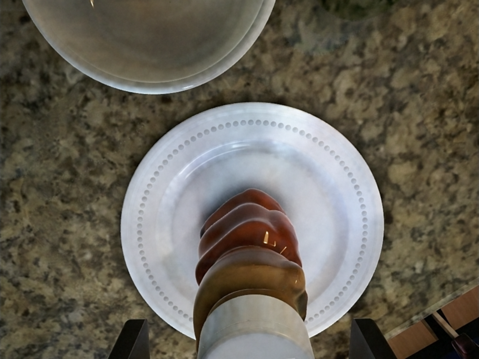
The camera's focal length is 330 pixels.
Give the distance from the end effector fingertips to the spot at x=52, y=25. Reply in plain English.

Measured at the fingertips, my distance to the spot at x=52, y=25 is 171 mm.

Where does the spot at x=9, y=149 sit, left or right, with respect to the gripper? Reply in plain English.

Relative to the gripper, the spot at x=9, y=149 is on the left.

Does the spot at x=77, y=107 appear on the right-hand side relative to the gripper? (yes/no)

No.

how far do I still have to push forward to be even with the spot at x=77, y=107
Reply in plain English.

Along where the gripper points, the separation between its tips and the spot at x=77, y=107 is 125 mm.

